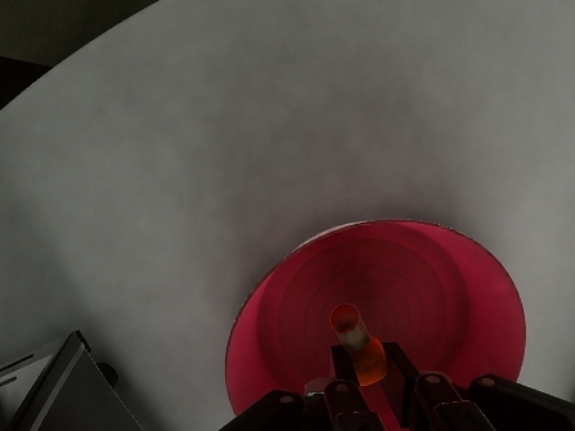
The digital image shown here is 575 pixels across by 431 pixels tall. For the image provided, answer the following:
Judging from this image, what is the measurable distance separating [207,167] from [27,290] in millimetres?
123

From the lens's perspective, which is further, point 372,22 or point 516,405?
point 372,22

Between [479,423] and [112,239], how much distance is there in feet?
0.551

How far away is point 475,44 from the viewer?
6.21 inches

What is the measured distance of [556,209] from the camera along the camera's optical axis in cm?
17.0

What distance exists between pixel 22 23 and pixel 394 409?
47.99 inches

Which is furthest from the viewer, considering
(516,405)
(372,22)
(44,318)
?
(44,318)

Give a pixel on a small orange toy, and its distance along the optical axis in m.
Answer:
(364,353), 0.145 m

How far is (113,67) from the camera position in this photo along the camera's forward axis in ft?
0.530

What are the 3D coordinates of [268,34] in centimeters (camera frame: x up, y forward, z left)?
(7.9, 15.9, 0.9)

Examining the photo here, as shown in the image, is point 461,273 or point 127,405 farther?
point 127,405

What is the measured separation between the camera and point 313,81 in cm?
16.3

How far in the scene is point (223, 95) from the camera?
0.164 metres

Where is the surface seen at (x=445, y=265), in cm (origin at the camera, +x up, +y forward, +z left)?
(-2.2, 17.3, -7.4)

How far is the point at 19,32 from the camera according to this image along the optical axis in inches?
33.19

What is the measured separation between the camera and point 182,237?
0.574ft

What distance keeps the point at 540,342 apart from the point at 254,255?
16.8cm

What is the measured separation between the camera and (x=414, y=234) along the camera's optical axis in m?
0.170
